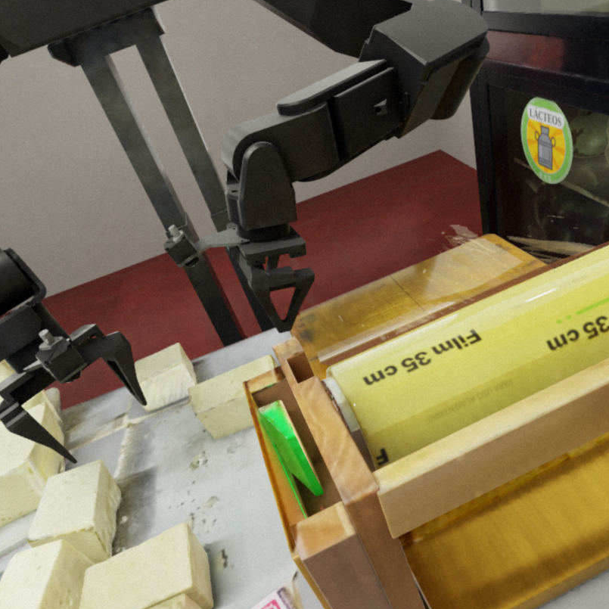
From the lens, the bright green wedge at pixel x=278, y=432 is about 40 cm away.
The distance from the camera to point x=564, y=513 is 41 cm.
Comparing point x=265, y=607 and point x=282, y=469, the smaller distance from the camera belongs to point x=282, y=469.
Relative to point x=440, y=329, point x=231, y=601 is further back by 9 cm.
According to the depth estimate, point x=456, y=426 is 34 cm from the camera.
